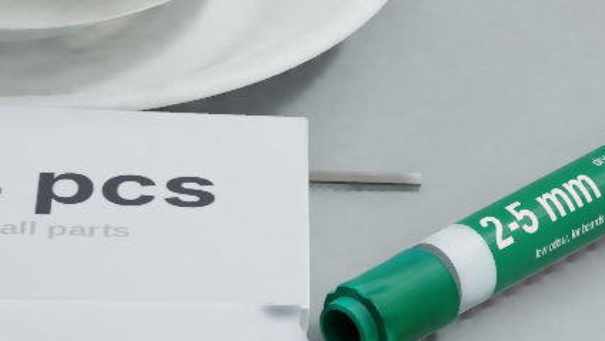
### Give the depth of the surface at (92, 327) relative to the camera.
The surface at (92, 327) sits about 0.695 m away.

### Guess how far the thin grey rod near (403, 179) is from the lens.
The depth is 0.805 m.

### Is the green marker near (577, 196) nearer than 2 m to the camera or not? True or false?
True

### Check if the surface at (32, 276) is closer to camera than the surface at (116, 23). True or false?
True

